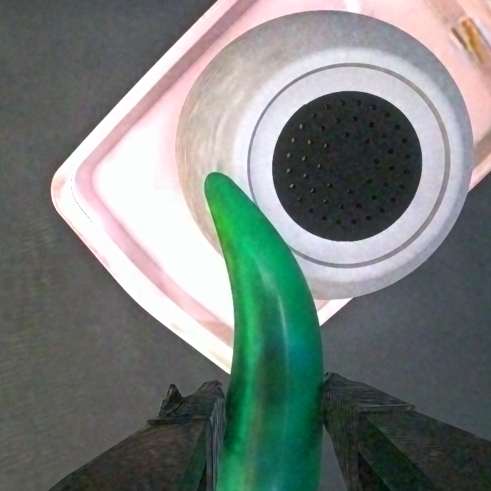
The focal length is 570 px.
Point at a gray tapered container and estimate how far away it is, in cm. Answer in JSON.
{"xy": [379, 244], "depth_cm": 18.7}
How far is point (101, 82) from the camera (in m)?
0.28
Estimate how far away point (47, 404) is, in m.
0.31
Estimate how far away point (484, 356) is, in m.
0.32
